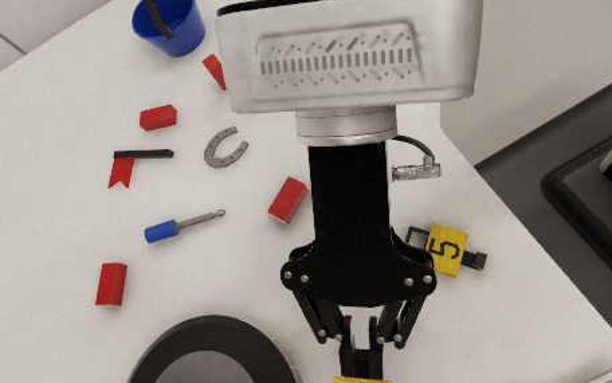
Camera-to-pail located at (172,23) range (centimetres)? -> About 55.4cm
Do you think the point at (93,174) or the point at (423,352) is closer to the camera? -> The point at (423,352)
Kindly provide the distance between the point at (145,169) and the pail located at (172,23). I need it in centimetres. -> About 20.5cm
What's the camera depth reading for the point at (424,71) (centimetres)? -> About 14.7cm
